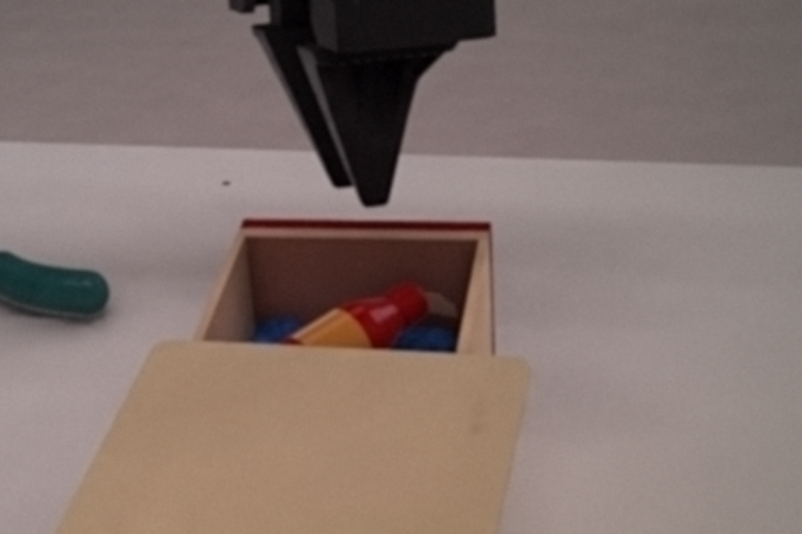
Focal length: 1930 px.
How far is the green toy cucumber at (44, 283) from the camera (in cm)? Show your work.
Real span ≈ 2.3 cm
Edges: (39, 310), (49, 265)
Span in pixels = √((49 - 39)² + (310 - 265)²) = 46 px
Distance = focal length · real span / span in pixels = 1930 · 2.3 / 46 = 96.5 cm
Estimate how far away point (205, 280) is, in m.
0.99
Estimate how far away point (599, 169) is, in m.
1.06
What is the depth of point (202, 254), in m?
1.01
